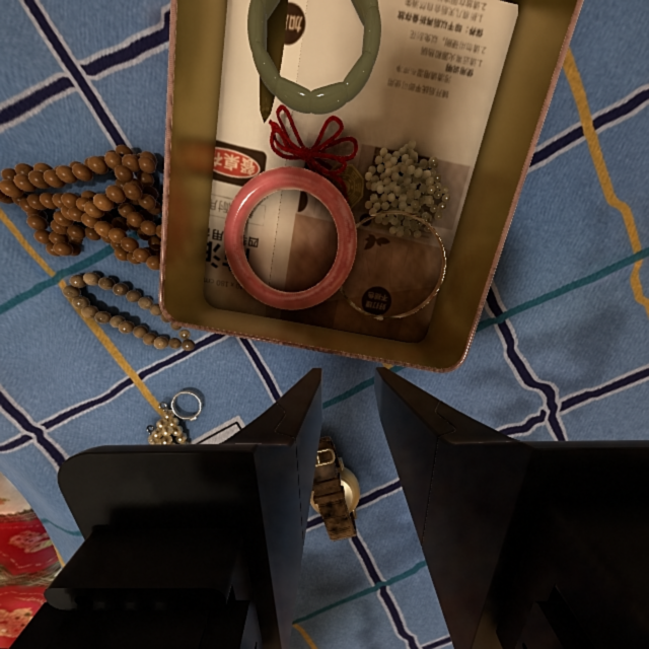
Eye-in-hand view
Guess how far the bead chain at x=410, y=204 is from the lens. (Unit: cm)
14.7

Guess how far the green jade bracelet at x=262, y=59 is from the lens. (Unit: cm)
12.6

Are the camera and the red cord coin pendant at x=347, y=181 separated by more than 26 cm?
No.

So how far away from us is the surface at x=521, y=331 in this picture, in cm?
17.0

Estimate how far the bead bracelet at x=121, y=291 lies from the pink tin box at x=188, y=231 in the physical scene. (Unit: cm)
7.0

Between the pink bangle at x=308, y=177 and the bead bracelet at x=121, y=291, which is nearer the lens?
pink bangle

